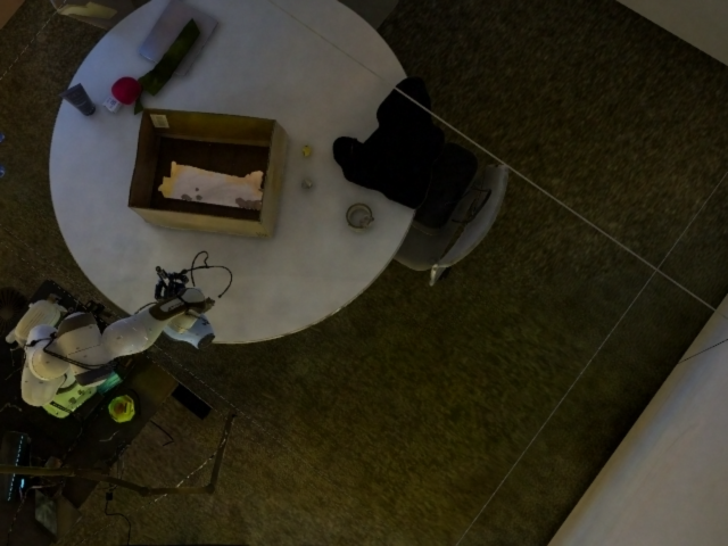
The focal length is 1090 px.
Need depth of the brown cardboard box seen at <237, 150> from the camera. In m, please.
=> 3.96 m
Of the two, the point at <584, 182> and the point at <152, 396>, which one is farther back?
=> the point at <584, 182>
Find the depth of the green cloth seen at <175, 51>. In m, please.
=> 4.02 m
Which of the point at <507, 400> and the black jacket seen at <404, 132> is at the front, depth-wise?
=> the black jacket seen at <404, 132>
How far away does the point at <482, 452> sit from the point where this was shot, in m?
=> 4.42 m
